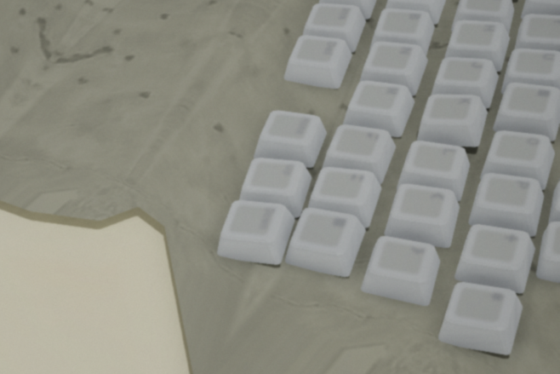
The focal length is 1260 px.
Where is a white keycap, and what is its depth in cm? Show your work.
Position in the image: (326, 254)
Opposite edges: (293, 232), (359, 249)
Size in pixels = sqrt((359 - 293)**2 + (249 - 232)**2) = 68 px
Physical size ~ 1.6 cm
Distance from the camera = focal length * physical size / size in pixels = 1260 * 1.6 / 68 = 29.6 cm
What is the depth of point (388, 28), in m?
0.357
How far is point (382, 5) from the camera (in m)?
0.375
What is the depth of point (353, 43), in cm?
35.8
